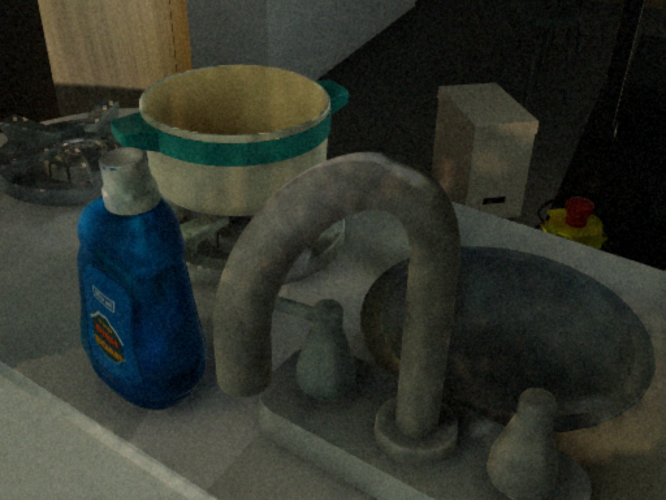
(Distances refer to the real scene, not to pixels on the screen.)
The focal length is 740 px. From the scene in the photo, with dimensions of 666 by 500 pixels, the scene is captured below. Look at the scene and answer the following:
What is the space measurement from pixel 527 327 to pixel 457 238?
24.3 centimetres

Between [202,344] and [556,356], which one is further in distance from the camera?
[556,356]

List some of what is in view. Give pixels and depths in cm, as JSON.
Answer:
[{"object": "blue bottle", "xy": [152, 315], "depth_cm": 32.8}]

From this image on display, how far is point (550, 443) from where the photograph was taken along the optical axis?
29.1 cm

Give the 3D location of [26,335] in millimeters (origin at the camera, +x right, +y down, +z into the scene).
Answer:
(-170, 47, 409)

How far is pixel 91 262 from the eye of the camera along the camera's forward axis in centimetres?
33.1

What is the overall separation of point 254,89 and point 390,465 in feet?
1.037

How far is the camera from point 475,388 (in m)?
0.474

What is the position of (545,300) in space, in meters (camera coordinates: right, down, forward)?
(0.139, 0.033, 0.484)

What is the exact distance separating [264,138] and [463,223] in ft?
0.544

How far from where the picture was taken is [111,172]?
0.308 m

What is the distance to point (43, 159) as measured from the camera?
21.50 inches

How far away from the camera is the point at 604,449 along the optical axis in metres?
0.351

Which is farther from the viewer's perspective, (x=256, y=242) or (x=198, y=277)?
(x=198, y=277)

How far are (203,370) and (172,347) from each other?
2.9 centimetres

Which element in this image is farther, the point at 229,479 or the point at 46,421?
the point at 46,421

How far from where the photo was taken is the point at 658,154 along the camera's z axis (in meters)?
1.382

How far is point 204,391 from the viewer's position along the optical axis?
0.377m
